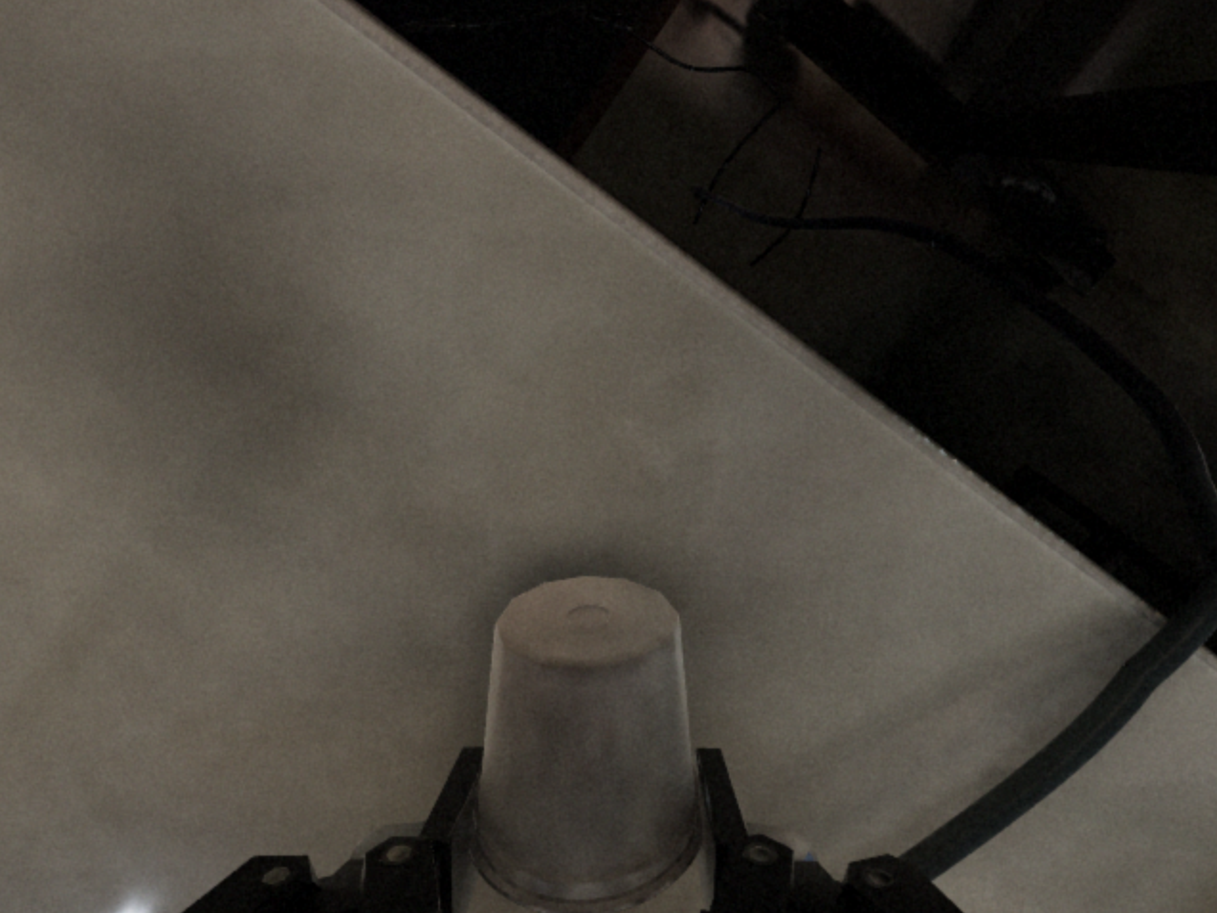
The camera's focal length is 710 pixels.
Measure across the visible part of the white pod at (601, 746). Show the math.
Actual size ≈ 4.0 cm
Edges: (484, 746), (690, 746)
Size in pixels = 690 − 484 = 206 px
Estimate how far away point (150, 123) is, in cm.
12.7
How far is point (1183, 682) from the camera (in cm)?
21.1
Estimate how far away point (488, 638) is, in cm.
17.6
